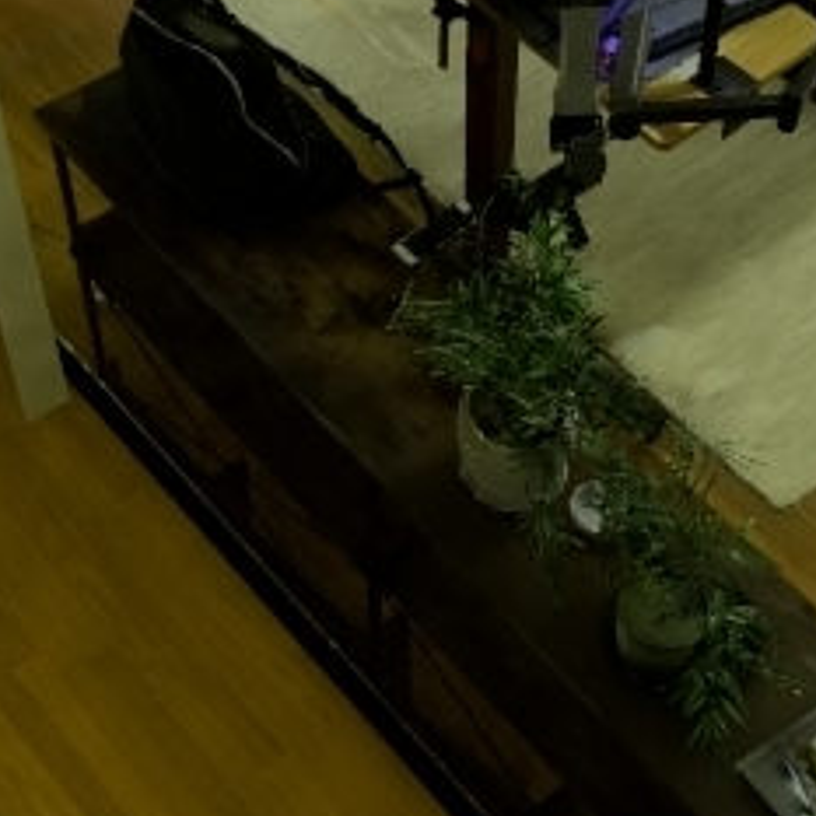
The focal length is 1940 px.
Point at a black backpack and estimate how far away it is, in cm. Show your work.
Pixel: (225, 124)
Endpoints: (203, 214), (313, 70)
Apparent size = sqrt((313 - 203)^2 + (214 - 70)^2) = 181 px
Physical size ≈ 28.4 cm
Depth = focal length * physical size / apparent size = 1940 * 28.4 / 181 = 304.4 cm
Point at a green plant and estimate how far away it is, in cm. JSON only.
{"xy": [502, 450], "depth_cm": 267.3}
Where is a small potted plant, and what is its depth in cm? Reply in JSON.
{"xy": [663, 642], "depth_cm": 259.3}
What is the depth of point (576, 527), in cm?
280.1
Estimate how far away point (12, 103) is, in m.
4.277
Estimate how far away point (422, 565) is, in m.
3.107
